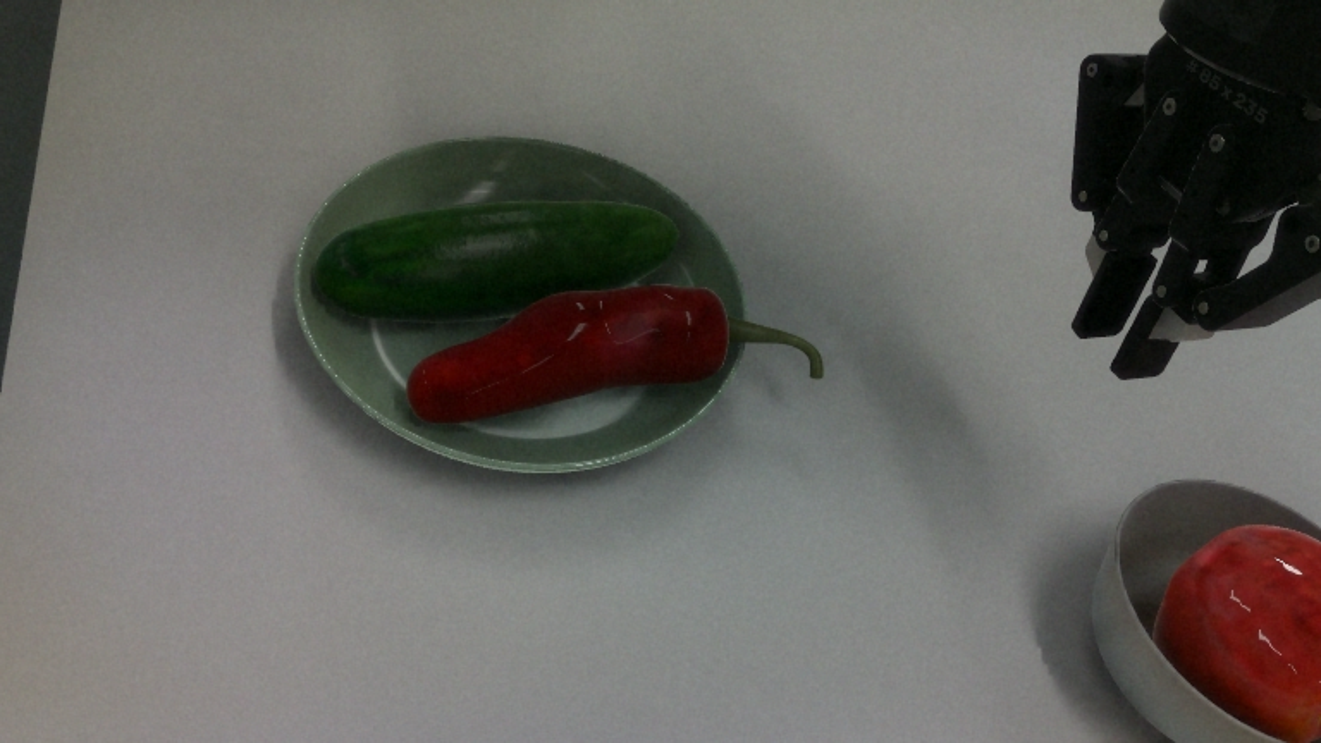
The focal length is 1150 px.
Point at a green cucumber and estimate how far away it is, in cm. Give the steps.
Pixel: (499, 281)
Opposite edges: (314, 278), (677, 242)
Apparent size = sqrt((677 - 314)**2 + (278 - 242)**2) = 365 px
Actual size ~ 16.4 cm
Distance = focal length * actual size / apparent size = 1150 * 16.4 / 365 = 51.7 cm
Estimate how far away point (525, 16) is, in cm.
69.0
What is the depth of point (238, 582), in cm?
41.5
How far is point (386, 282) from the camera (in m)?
0.477
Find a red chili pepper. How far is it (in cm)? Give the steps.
Pixel: (632, 348)
Opposite edges: (411, 370), (764, 326)
Apparent size = sqrt((764 - 411)**2 + (370 - 326)**2) = 356 px
Actual size ~ 15.1 cm
Distance = focal length * actual size / apparent size = 1150 * 15.1 / 356 = 48.8 cm
